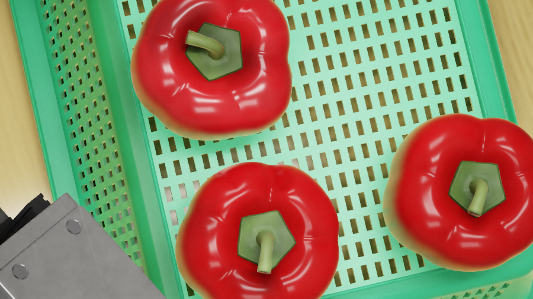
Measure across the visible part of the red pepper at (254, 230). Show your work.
True size ≈ 7.2 cm
Edges: (178, 230), (338, 230)
Apparent size = 338 − 178 = 160 px
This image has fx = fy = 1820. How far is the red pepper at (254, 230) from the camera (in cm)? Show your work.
Depth = focal length × true size ÷ apparent size = 1820 × 7.2 ÷ 160 = 81.9 cm
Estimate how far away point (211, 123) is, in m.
0.812
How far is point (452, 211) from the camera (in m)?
0.822
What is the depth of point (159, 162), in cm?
88.1
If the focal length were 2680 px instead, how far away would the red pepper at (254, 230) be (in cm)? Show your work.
Depth = focal length × true size ÷ apparent size = 2680 × 7.2 ÷ 160 = 120.6 cm
